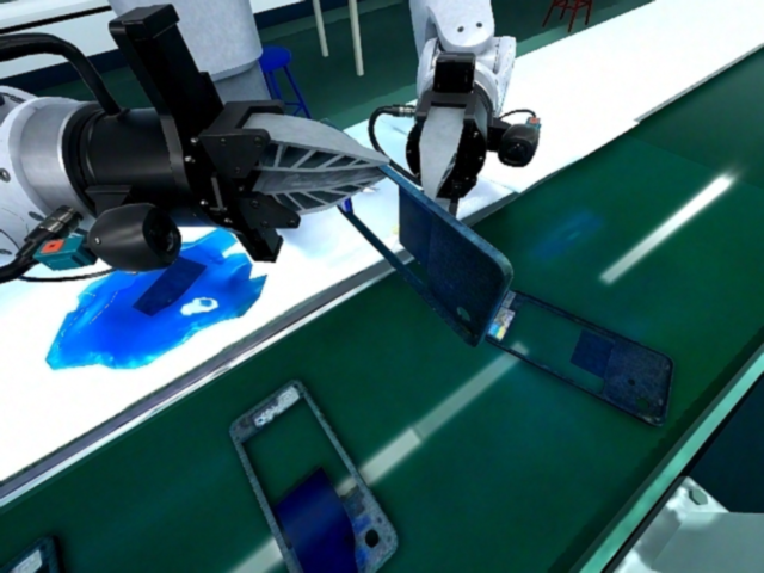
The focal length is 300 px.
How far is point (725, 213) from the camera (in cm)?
40.7
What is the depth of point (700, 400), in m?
0.278
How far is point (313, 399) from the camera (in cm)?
30.1
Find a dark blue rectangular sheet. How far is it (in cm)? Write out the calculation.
Pixel: (312, 511)
Edges: (290, 541), (348, 515)
Apparent span = √((348 − 290)² + (541 − 515)²) = 64 px
Actual span ≈ 4.7 cm
Distance from the camera = focal length × actual span / apparent span = 300 × 4.7 / 64 = 22.0 cm
